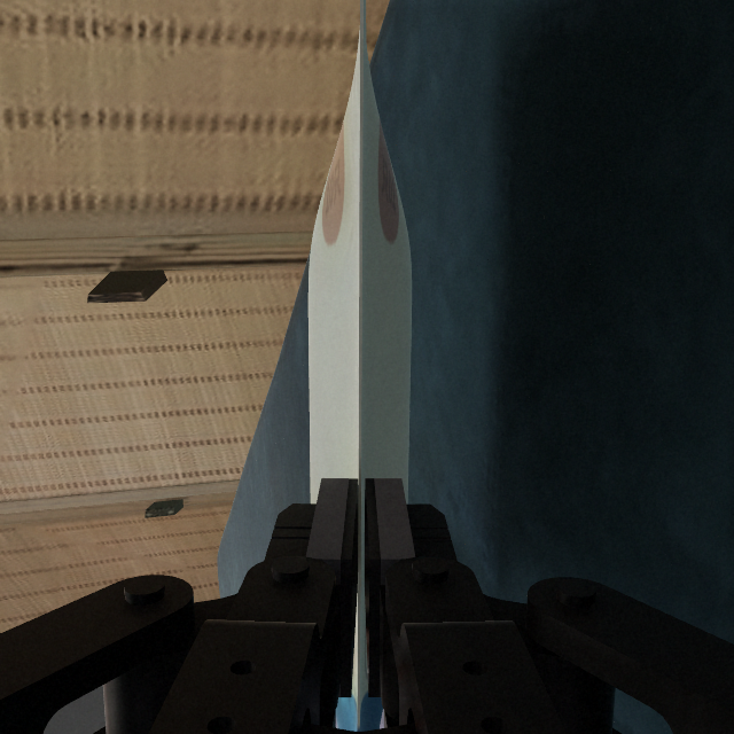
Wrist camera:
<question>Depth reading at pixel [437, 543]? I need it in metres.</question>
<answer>About 0.136 m.</answer>
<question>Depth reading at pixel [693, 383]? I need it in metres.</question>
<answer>About 0.227 m.</answer>
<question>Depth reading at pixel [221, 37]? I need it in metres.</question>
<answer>About 0.619 m.</answer>
